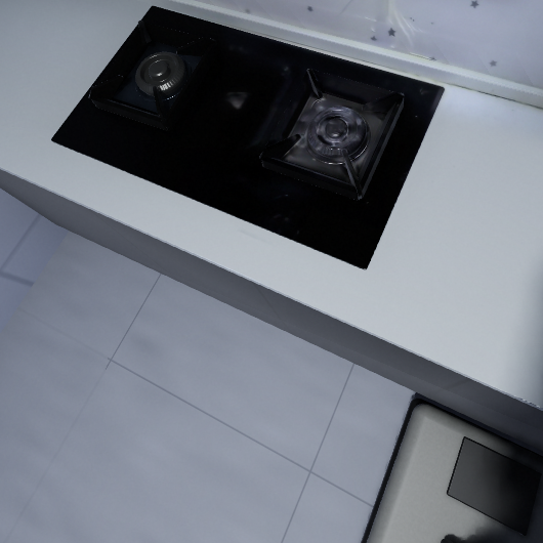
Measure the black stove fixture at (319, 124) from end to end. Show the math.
Actual size ≈ 21.8 cm
Endpoints: (285, 109), (383, 152)
Size in pixels = √((383 − 285)² + (152 − 109)²) = 107 px
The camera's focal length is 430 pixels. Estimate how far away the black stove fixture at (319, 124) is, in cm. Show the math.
Depth = focal length × actual size ÷ size in pixels = 430 × 21.8 ÷ 107 = 87.6 cm
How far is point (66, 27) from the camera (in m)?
1.123
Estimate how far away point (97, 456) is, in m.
1.441
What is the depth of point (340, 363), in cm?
145.4
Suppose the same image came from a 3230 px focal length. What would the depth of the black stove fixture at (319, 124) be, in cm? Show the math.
Depth = focal length × actual size ÷ size in pixels = 3230 × 21.8 ÷ 107 = 658.1 cm
